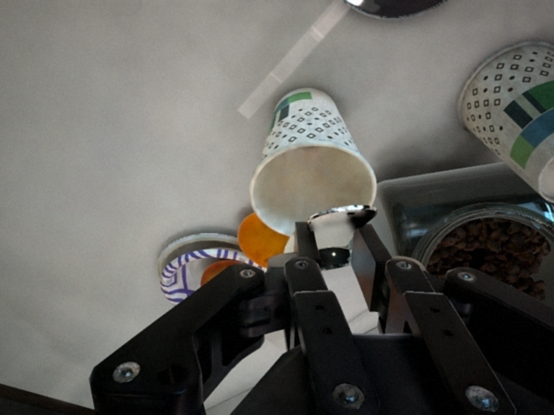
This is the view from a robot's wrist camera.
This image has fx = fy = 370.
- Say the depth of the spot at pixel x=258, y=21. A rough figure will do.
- 29 cm
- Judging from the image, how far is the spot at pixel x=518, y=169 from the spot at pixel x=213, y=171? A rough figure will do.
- 27 cm
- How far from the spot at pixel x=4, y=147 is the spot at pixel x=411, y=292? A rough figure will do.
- 42 cm
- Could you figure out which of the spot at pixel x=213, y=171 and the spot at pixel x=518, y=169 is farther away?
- the spot at pixel x=213, y=171
